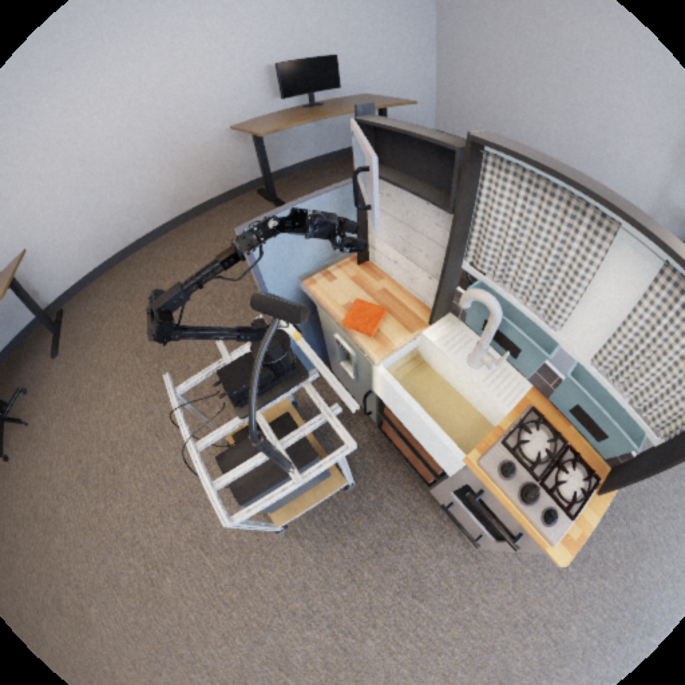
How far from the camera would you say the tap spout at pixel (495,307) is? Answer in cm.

About 57.3 centimetres

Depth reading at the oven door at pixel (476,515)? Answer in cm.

About 74.1 centimetres

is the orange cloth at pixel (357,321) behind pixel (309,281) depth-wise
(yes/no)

No

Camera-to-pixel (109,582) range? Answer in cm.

About 78.7 centimetres

